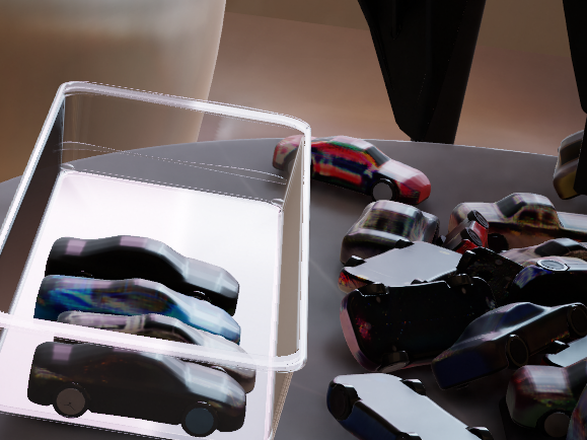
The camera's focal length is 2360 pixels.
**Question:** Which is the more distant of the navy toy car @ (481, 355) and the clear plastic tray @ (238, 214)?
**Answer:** clear plastic tray

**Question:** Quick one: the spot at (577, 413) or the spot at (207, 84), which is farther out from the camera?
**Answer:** spot at (207, 84)

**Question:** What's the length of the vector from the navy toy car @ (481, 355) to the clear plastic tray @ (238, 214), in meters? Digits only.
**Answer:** 0.19

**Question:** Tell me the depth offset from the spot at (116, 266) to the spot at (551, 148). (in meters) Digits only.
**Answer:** 1.80

